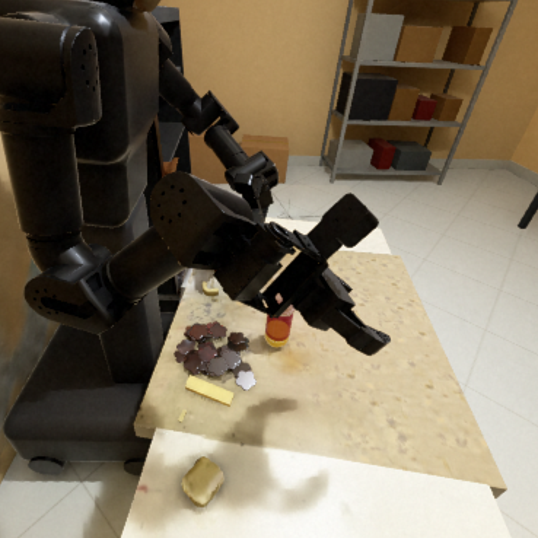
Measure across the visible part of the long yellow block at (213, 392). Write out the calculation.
Real span ~ 9.4 cm
Endpoints: (186, 381), (231, 400)
Span in pixels = sqrt((231 - 186)**2 + (400 - 381)**2) = 49 px
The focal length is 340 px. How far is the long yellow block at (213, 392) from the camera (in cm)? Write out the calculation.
Distance = focal length * real span / span in pixels = 340 * 9.4 / 49 = 65.2 cm
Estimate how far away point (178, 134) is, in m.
1.710
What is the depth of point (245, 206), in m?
0.437
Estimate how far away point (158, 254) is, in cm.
43.5
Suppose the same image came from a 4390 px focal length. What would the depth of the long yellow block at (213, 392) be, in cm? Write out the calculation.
Distance = focal length * real span / span in pixels = 4390 * 9.4 / 49 = 842.2 cm
